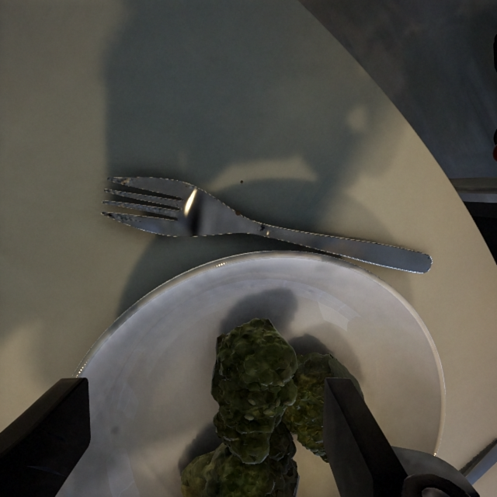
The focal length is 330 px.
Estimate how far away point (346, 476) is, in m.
0.07
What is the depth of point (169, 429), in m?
0.18
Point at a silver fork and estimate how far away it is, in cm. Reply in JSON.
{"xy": [196, 211], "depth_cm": 17.4}
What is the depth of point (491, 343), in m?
0.23
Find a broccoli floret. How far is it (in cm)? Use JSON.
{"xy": [242, 354], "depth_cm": 14.8}
